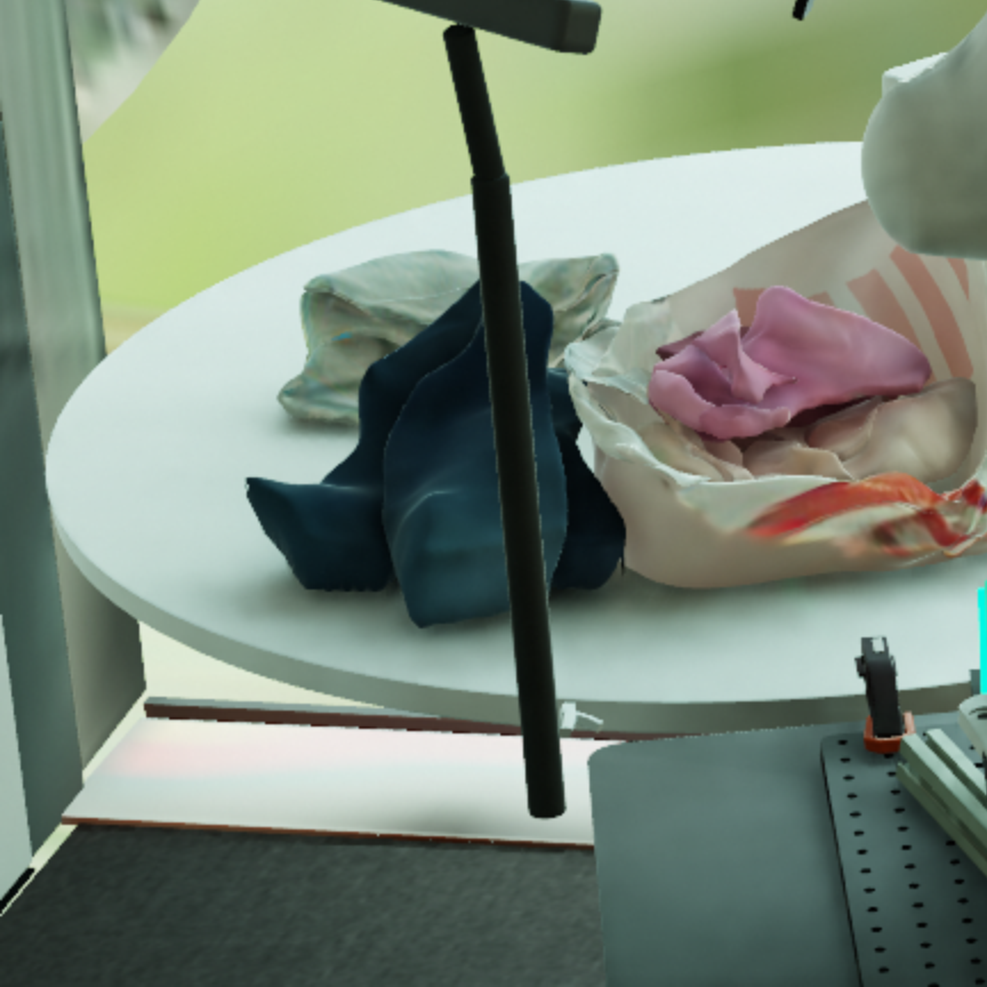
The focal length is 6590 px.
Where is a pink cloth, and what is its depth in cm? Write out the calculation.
Pixel: (729, 394)
Edges: (649, 396), (886, 328)
Apparent size = √((886 - 649)² + (396 - 328)²) = 247 px
Real size ≈ 16.3 cm
Distance = focal length · real size / apparent size = 6590 · 16.3 / 247 = 434.9 cm
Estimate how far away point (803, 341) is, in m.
4.208
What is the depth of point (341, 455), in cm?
438.3
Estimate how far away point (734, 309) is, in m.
4.304
